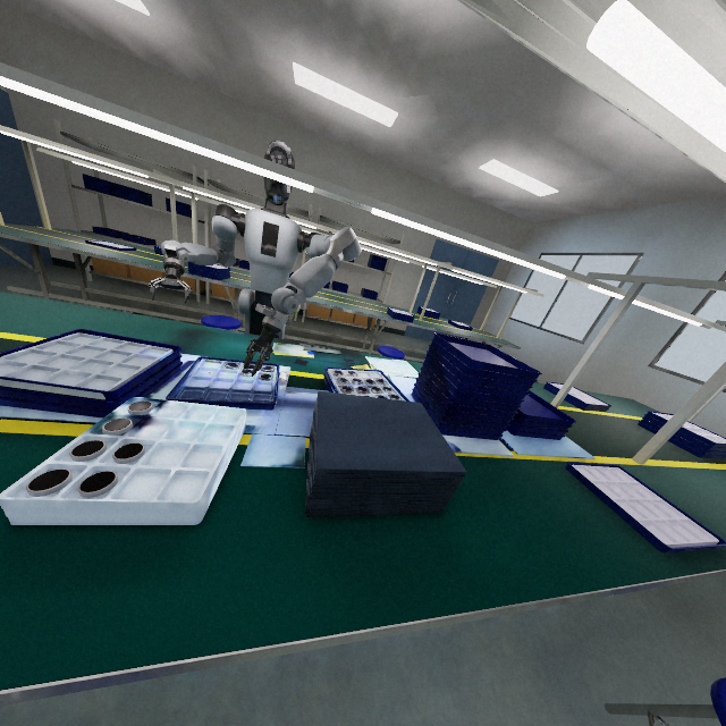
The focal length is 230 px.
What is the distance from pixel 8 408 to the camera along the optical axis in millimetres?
516

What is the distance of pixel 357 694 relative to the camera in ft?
2.406

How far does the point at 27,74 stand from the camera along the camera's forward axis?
2.205 feet

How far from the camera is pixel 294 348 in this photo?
1.222 metres

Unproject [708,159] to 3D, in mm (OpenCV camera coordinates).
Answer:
(453, -267, 297)

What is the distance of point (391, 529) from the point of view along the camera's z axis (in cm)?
49.1

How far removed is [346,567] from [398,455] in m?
0.217

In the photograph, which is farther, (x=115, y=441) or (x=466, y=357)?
(x=466, y=357)

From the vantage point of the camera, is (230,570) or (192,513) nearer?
(230,570)

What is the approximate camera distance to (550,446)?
0.960 meters

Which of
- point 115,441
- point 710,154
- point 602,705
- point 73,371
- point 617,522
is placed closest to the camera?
point 710,154

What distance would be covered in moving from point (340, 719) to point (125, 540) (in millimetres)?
913

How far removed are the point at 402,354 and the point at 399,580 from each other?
7.171ft

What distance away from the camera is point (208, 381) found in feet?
2.502

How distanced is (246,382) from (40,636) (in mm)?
597

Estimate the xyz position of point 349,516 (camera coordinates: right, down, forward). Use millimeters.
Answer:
(-28, 335, 492)

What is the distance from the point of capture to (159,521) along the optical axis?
1.288ft
